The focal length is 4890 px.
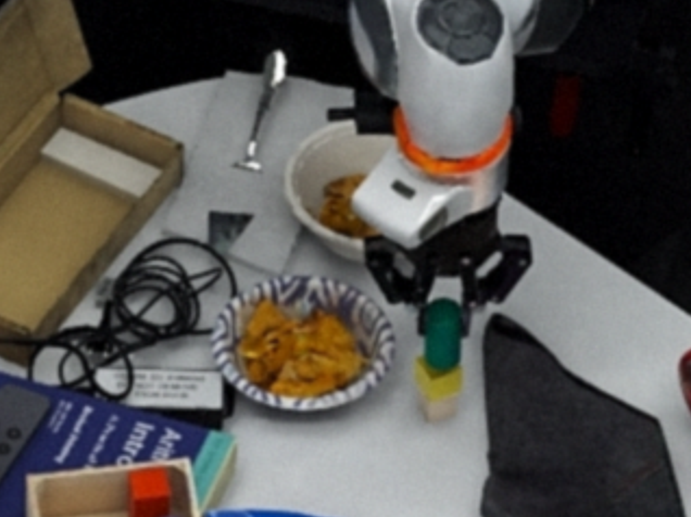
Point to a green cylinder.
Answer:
(437, 357)

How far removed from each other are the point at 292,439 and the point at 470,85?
0.454 meters

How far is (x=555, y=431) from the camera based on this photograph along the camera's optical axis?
4.053m

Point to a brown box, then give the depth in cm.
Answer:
(55, 237), 419.9 cm

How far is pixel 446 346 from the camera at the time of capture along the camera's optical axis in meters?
3.984

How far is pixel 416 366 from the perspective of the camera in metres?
4.050

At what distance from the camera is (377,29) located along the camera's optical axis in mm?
3789

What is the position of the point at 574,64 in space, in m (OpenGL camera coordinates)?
(0.200, 0.169, -4.261)

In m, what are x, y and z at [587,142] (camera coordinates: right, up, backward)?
(0.267, 0.128, -5.395)

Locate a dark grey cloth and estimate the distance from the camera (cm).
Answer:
(589, 509), 399.2 cm

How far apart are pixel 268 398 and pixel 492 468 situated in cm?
19.4

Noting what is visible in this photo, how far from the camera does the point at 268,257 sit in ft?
13.731

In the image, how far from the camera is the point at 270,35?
5.482 meters

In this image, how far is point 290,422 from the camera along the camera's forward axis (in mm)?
4068

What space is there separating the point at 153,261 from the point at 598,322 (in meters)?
0.384

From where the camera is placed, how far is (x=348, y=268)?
4.193m
